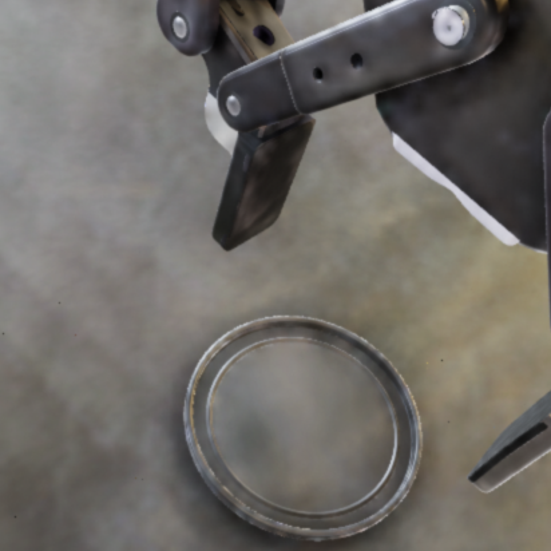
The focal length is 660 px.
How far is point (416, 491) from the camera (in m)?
0.22
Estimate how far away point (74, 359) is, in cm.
21.2
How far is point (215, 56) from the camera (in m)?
0.14
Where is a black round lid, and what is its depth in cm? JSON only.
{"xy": [302, 447], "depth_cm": 21.7}
